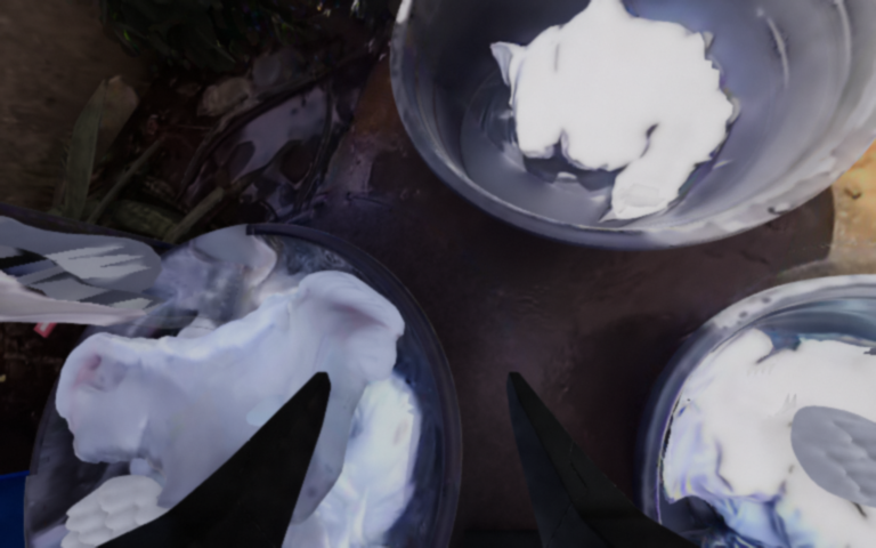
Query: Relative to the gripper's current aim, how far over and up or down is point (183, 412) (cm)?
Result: 28.1 centimeters to the left, 20.2 centimeters down
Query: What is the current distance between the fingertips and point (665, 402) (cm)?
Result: 32.4 centimeters
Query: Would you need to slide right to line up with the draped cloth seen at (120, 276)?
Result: Nope
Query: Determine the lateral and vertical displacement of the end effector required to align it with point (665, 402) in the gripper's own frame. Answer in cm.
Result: 25.1 centimeters to the right, 17.4 centimeters down
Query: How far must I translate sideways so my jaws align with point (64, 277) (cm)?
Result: 24.7 centimeters to the left
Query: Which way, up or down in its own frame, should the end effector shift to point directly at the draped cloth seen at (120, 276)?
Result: Down
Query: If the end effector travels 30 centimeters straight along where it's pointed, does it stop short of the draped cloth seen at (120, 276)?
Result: Nope
